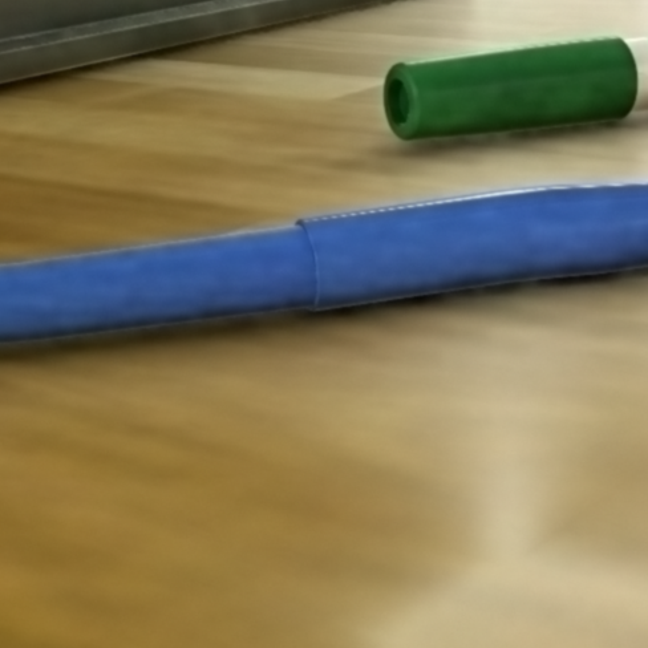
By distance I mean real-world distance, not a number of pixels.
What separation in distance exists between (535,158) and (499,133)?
0.92 inches

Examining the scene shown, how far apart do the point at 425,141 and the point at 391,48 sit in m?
0.11

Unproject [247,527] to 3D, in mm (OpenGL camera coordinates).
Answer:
(-7, -19, -169)

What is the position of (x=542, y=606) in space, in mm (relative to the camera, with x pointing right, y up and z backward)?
(18, -24, -151)

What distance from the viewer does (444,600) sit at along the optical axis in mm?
152

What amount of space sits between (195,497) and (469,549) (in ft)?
0.10

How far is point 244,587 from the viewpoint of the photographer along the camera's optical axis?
0.514 ft

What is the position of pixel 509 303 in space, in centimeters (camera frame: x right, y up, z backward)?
(2.4, 0.3, -23.3)

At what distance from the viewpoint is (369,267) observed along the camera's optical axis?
0.23m

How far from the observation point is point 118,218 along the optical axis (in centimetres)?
28.6

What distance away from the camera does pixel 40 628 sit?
15.1 cm

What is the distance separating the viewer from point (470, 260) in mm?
231

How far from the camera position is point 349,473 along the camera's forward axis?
0.592 ft

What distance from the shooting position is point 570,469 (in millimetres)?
179

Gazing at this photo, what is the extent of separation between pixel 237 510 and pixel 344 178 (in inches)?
5.54

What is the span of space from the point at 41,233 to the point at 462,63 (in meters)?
0.09

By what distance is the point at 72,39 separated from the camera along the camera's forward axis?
1.377 ft
